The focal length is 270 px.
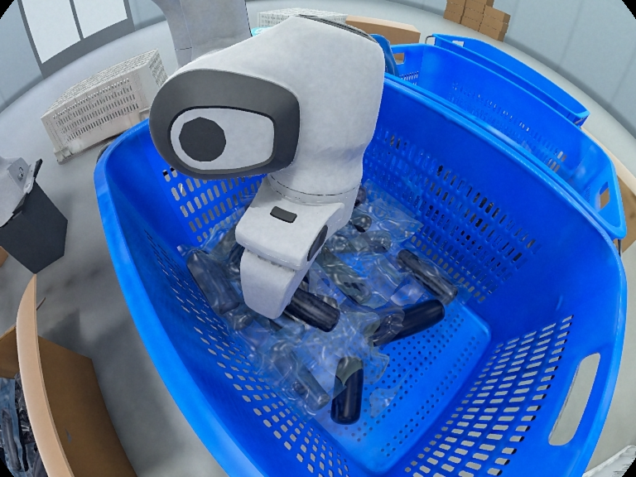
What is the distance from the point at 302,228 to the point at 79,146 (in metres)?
1.151

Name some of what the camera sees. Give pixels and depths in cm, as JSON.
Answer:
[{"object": "black cylinder", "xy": [426, 317], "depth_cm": 39.3}, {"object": "blue crate", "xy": [138, 189], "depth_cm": 31.6}, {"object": "off-white crate", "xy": [143, 73], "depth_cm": 68.1}, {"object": "open brown box", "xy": [77, 392], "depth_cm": 25.8}]

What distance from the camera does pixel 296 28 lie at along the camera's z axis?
130 millimetres

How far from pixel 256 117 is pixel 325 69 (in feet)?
0.173

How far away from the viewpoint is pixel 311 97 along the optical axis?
0.155 m

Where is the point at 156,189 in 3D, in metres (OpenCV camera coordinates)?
(-0.246, -0.075, 0.349)

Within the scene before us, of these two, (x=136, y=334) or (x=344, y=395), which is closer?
(x=344, y=395)

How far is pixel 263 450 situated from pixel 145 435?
379 mm

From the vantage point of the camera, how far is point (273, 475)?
0.336ft

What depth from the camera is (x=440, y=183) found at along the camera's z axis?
37.9cm

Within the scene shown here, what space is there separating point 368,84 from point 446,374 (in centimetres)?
44.6

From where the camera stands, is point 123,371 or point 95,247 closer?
point 123,371

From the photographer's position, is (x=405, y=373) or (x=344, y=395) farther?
(x=405, y=373)

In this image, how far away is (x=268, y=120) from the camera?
149mm

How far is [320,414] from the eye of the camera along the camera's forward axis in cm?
34.8

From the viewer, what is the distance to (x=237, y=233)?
20.8 cm

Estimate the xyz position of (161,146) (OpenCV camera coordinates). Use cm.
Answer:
(-10.8, -6.3, 15.5)

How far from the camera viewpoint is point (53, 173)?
692mm
